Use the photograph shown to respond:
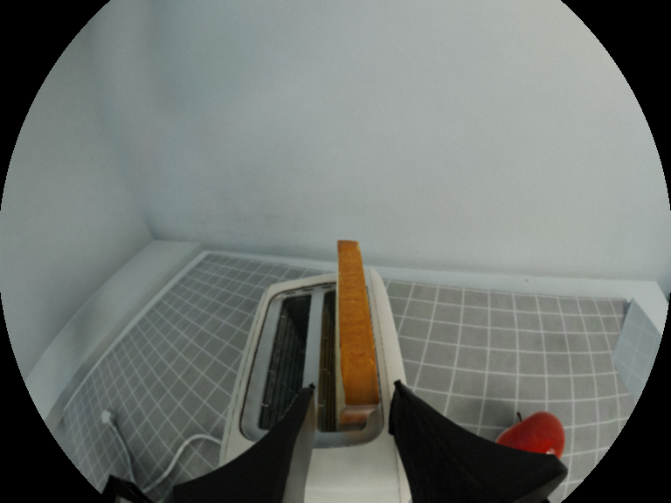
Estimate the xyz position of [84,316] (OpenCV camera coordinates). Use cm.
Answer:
(-105.5, 27.3, 53.5)

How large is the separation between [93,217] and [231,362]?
1.105m

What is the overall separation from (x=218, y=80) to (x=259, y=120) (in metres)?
0.149

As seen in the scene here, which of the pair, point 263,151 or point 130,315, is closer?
point 263,151

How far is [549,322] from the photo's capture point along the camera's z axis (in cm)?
25.0

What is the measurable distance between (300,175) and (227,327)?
13.33 inches

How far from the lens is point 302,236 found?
528 millimetres

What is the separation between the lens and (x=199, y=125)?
0.445m

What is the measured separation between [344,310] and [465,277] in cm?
36.2

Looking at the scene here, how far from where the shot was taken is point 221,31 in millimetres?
278

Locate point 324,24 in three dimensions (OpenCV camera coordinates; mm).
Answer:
(-17, -351, 236)

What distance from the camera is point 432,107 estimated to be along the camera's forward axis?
0.270m

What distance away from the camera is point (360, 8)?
0.204 meters

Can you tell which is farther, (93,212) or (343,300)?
(93,212)

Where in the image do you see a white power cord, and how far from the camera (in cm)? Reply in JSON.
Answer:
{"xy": [197, 435], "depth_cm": 21.3}

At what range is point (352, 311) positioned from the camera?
0.121 m

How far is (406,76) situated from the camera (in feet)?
0.836

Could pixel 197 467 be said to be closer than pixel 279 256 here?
Yes
